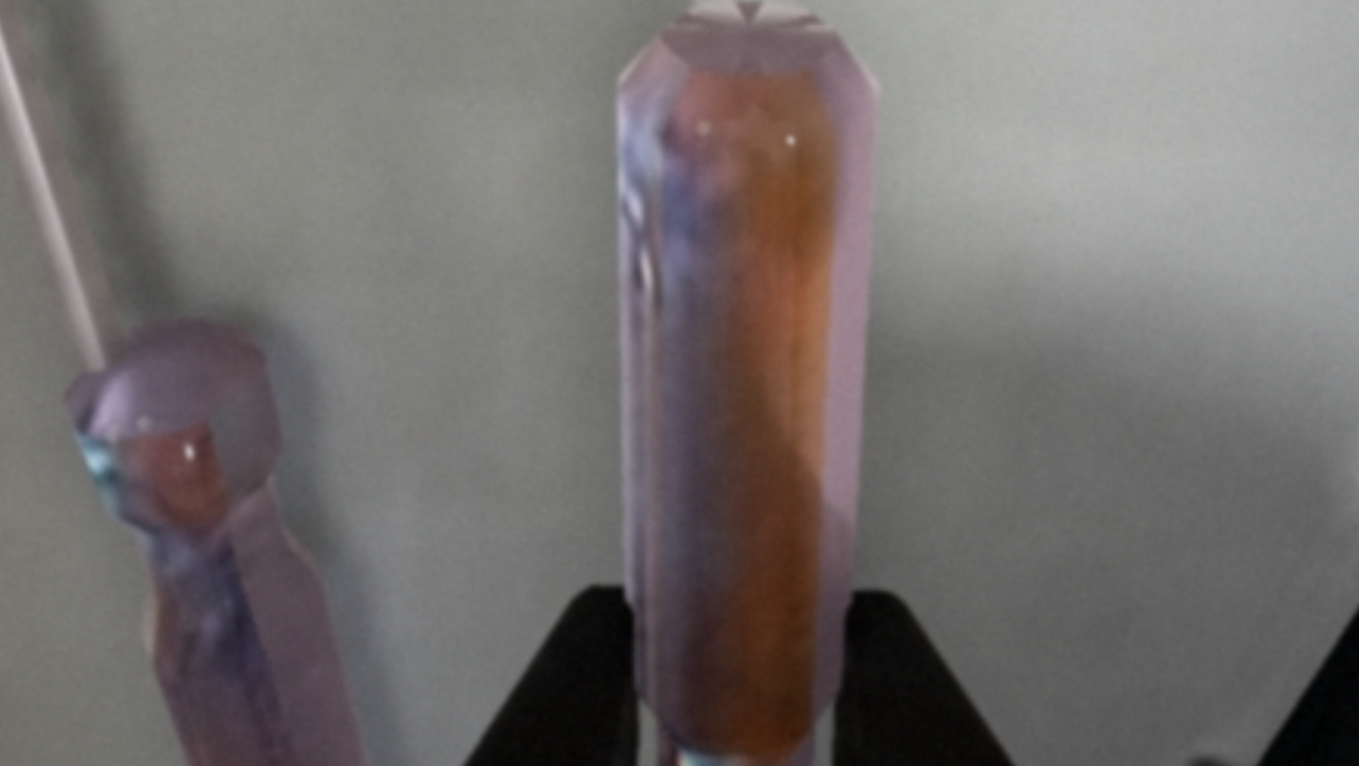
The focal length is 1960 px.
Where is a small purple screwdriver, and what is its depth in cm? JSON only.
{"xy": [766, 242], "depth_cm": 8.7}
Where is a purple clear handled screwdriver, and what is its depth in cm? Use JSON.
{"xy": [217, 411], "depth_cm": 11.1}
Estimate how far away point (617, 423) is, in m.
0.120
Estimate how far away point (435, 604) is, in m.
0.127
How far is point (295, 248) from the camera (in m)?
0.114
